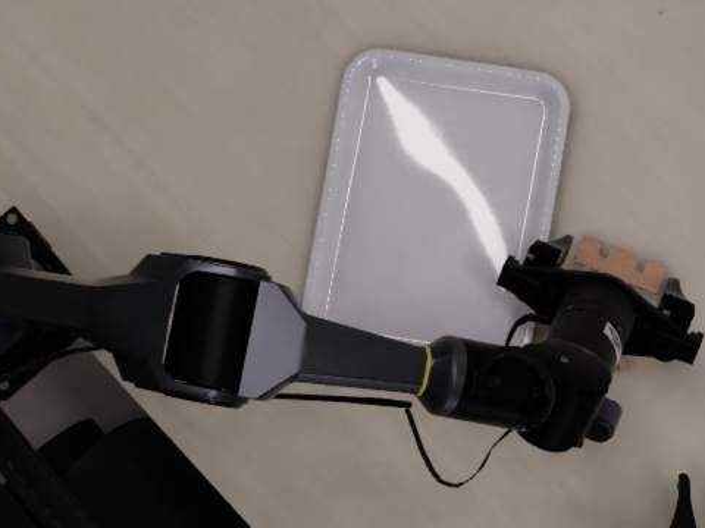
<question>How far back from the lens is the surface at (354, 74), in feet?</question>
<answer>5.4 feet</answer>
<question>How far off is the notched wooden stick located at (652, 277) from whoever took this picture, in feet?</question>
<answer>5.3 feet</answer>
<question>Say whether the surface at (580, 352) is located less than 6 feet from the camera that shot this.</question>
<answer>Yes</answer>
